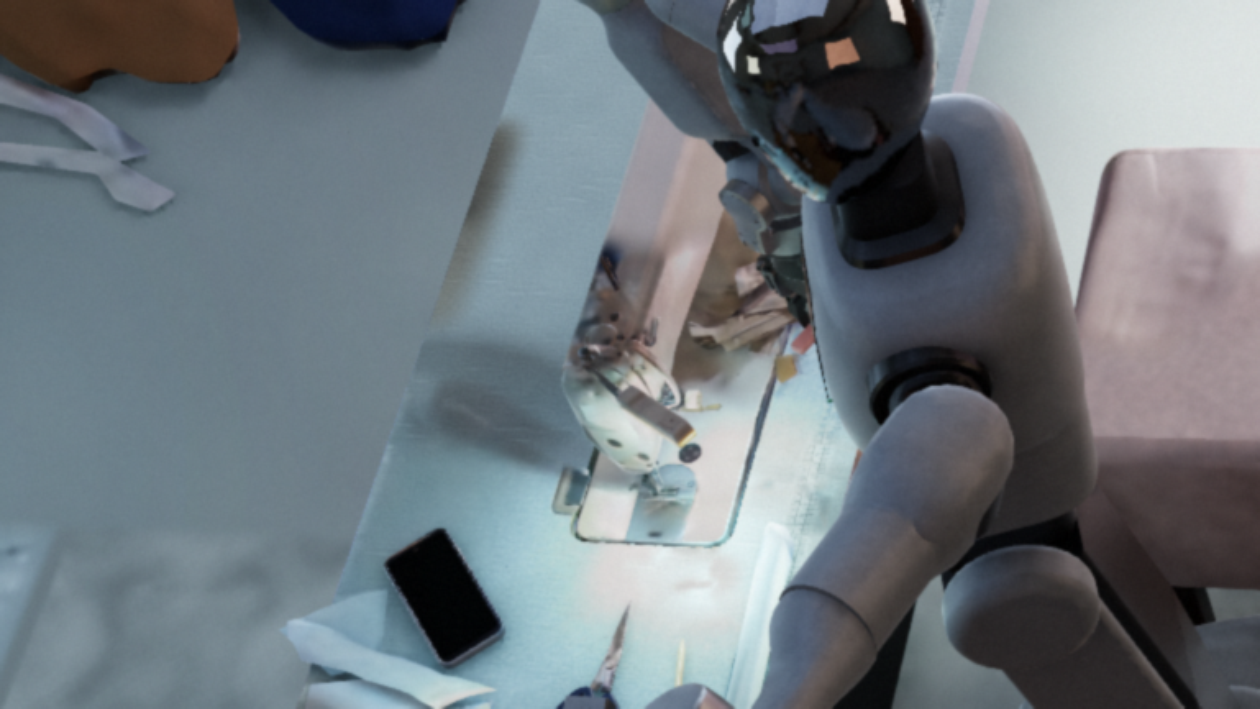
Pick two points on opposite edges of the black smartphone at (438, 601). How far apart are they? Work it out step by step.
True size ≈ 7.9 cm
Edges: (411, 617), (477, 579)
Size in the image = √((477 - 411)² + (617 - 579)²) = 76 px
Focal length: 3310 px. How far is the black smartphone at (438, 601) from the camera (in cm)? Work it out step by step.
Distance = focal length · true size / size in the image = 3310 · 7.9 / 76 = 344.1 cm
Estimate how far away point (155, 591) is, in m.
4.569
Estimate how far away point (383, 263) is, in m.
4.818
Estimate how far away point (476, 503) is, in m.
3.554
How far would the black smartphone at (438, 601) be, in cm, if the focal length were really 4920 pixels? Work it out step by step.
Distance = focal length · true size / size in the image = 4920 · 7.9 / 76 = 511.4 cm
